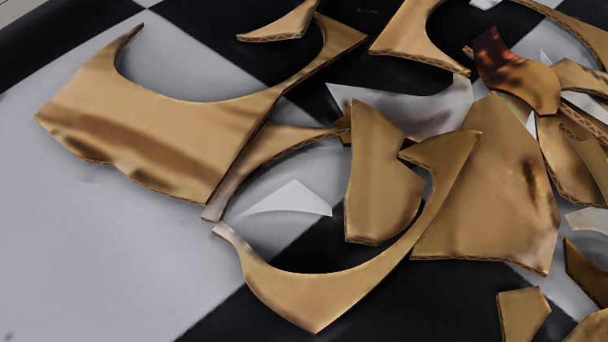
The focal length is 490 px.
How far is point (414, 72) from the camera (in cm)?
17.0
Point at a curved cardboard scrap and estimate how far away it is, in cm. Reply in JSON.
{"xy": [308, 305], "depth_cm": 11.7}
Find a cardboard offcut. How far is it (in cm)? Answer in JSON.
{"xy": [104, 133], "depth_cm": 14.9}
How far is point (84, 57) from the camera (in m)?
0.182
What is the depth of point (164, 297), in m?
0.123
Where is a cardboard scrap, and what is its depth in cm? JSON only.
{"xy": [392, 204], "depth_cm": 13.4}
